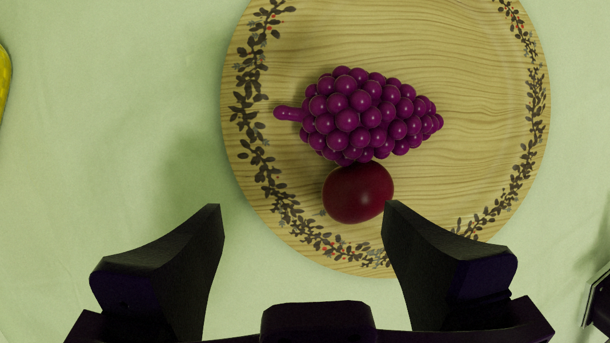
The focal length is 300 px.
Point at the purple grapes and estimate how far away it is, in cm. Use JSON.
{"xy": [374, 124], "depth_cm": 18.2}
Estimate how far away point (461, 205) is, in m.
0.249
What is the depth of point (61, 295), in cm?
25.7
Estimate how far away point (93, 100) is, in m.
0.235
